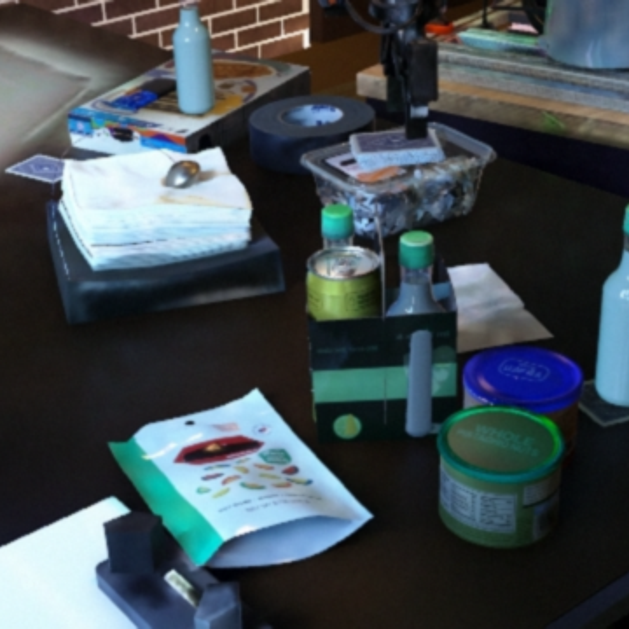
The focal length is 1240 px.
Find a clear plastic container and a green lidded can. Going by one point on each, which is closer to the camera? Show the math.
Clear plastic container: pixel (400, 203), depth ≈ 129.5 cm
Green lidded can: pixel (491, 518), depth ≈ 84.9 cm
Depths: 84.9 < 129.5
Closer to the camera: green lidded can
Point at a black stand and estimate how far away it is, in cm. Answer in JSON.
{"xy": [158, 283], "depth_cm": 120.3}
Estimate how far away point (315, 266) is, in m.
0.949
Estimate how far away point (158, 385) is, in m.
1.092
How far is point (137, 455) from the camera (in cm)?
98.0
